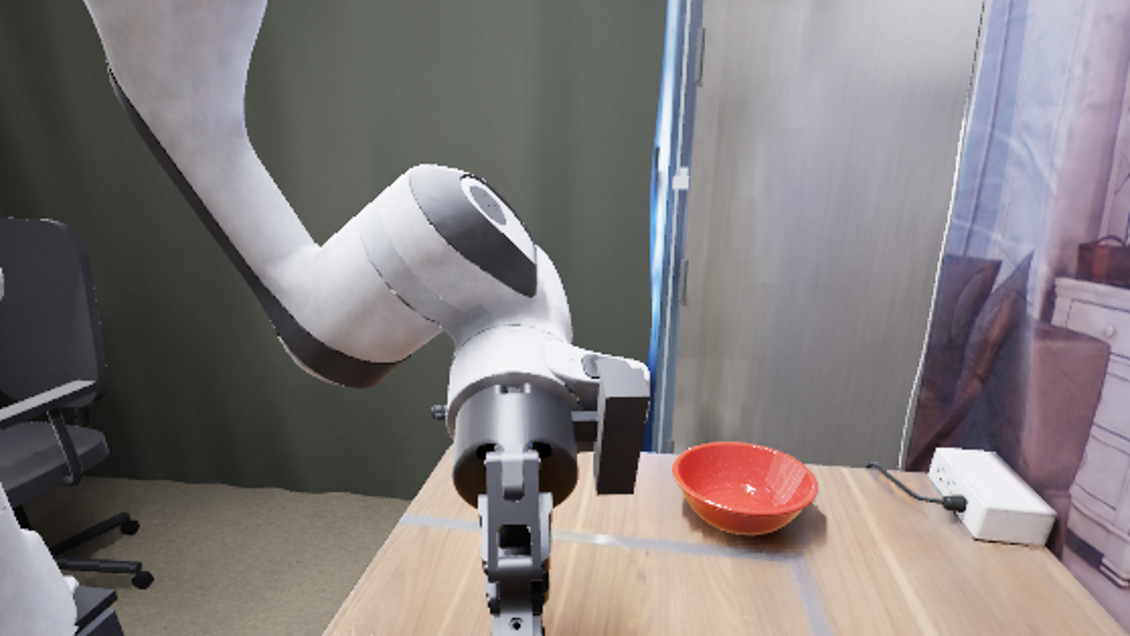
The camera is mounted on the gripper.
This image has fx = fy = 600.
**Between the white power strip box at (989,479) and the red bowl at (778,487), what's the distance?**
23.6 cm

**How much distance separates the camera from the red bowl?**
75.8 cm

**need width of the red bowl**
15.6 cm

